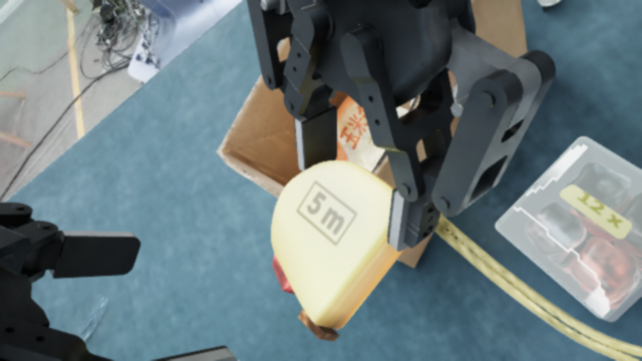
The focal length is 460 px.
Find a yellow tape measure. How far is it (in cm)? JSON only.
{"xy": [323, 249], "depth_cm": 22.0}
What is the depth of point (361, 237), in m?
0.213
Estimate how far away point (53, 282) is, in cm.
66.6
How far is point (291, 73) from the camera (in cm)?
19.8
